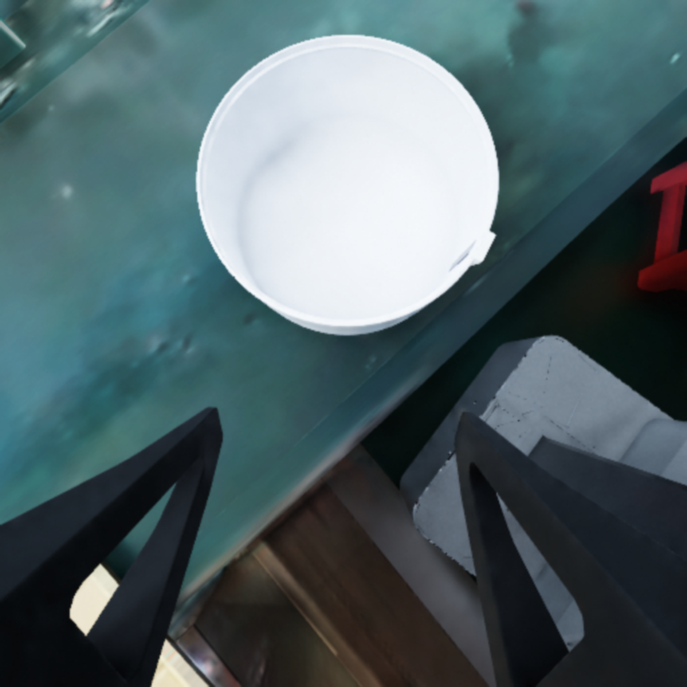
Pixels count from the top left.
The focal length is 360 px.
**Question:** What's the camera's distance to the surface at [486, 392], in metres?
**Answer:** about 0.81 metres

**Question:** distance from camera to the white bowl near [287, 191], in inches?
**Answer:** about 11 inches

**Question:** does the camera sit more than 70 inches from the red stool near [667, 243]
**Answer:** no

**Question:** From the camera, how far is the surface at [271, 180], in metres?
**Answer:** about 0.28 metres

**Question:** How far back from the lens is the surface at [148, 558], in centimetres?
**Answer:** about 9 centimetres

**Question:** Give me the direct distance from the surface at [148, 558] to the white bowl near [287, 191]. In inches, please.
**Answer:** about 10 inches

